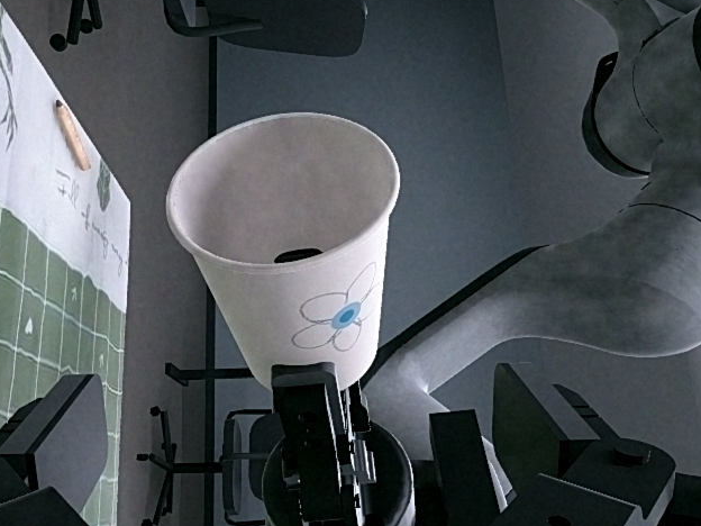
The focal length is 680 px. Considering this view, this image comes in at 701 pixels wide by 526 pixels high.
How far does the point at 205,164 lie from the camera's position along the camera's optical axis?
0.744ft

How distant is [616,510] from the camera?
83mm

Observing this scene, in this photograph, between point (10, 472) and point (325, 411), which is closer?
point (10, 472)

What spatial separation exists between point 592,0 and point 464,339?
318mm

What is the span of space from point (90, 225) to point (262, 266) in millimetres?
581

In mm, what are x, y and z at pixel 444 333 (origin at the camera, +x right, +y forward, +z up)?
(70, 521, -53)

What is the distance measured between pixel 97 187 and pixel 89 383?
645 millimetres

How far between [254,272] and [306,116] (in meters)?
0.076

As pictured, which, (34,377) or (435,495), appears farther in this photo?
(34,377)

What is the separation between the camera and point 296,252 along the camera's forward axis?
267mm

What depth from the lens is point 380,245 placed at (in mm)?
205

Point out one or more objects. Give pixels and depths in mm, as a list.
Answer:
- paper cup [262,162]: 242 mm

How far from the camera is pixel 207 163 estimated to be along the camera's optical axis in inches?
8.96

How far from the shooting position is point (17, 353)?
0.507 metres

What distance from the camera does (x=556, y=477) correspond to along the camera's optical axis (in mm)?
114

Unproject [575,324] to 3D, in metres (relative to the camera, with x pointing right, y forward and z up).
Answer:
(0.169, 0.525, -0.046)

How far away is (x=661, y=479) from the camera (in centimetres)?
9.9
